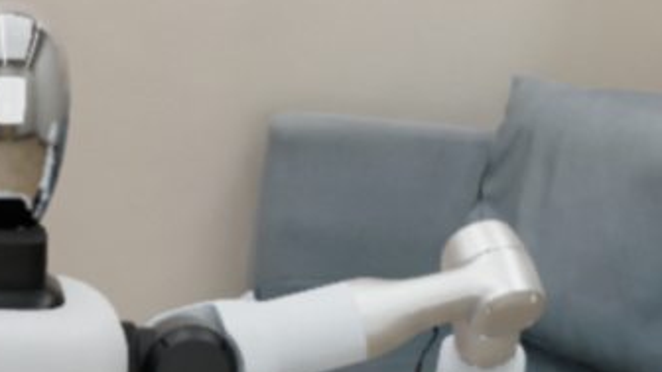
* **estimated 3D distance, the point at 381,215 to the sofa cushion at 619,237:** 0.57m
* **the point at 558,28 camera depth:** 4.20m
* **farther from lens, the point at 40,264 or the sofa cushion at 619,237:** the sofa cushion at 619,237
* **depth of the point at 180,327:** 2.28m
